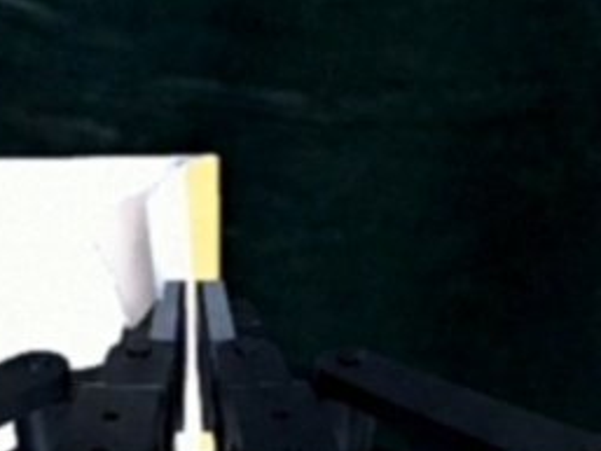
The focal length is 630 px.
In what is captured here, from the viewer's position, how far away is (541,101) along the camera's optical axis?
31.0cm

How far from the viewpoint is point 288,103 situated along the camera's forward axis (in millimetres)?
282

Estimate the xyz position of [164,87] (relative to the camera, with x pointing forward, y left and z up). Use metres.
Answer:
(0.269, 0.059, 0.061)

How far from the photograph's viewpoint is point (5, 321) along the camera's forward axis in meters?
0.27

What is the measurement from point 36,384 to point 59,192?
18.4cm

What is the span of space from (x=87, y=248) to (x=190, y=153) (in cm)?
6.4

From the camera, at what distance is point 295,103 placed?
0.28 m

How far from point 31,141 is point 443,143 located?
19.3 centimetres

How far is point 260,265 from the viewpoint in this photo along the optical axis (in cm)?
29.4

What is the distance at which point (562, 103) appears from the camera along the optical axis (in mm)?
313

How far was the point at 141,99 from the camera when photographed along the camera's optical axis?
26.8cm

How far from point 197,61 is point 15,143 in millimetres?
90

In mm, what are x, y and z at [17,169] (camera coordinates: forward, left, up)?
(259, 125, 23)

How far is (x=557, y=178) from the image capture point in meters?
0.32

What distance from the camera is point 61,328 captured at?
10.94 inches

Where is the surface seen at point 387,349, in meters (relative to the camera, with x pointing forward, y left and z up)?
(0.317, -0.045, -0.063)
